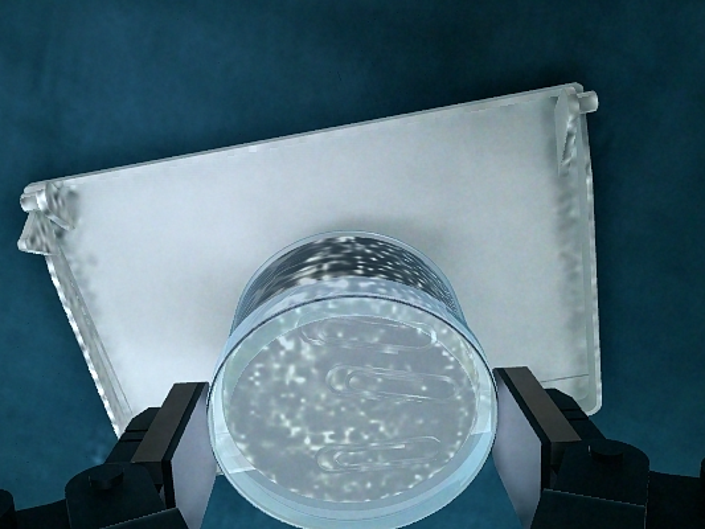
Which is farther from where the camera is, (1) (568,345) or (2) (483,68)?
(1) (568,345)

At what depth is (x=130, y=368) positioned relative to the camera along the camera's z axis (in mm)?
209

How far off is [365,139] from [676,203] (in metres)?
0.087

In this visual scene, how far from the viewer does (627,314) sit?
21.1 cm

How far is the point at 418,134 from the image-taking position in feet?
0.604

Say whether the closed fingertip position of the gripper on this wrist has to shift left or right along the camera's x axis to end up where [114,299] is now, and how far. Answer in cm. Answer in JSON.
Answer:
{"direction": "left", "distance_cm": 6.6}

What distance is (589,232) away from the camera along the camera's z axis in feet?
0.623

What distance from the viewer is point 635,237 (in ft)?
0.659

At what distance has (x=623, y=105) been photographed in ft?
0.608

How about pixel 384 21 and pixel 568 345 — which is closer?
pixel 384 21

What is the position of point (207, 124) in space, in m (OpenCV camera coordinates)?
(-0.037, -0.035, 0.183)

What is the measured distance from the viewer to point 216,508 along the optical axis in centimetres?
23.6

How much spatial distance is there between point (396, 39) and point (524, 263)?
70mm

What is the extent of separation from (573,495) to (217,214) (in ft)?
0.412

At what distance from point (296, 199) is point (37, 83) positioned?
0.228ft

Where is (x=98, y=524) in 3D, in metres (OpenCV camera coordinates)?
(-0.034, 0.035, 0.097)

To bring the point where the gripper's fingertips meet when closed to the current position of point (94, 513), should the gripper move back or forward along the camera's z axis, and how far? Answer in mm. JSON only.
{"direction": "back", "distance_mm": 53}

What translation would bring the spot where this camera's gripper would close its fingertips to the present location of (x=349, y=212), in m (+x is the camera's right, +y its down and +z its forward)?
(-0.001, -0.047, 0.039)

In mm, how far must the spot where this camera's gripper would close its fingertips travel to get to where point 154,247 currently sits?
77

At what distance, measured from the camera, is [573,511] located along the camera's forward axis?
87 millimetres

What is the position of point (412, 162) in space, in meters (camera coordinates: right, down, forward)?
(0.015, -0.026, 0.187)

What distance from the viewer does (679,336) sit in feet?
0.706

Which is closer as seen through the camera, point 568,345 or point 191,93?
point 191,93

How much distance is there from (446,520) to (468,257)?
98 mm

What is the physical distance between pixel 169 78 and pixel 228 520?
0.470ft
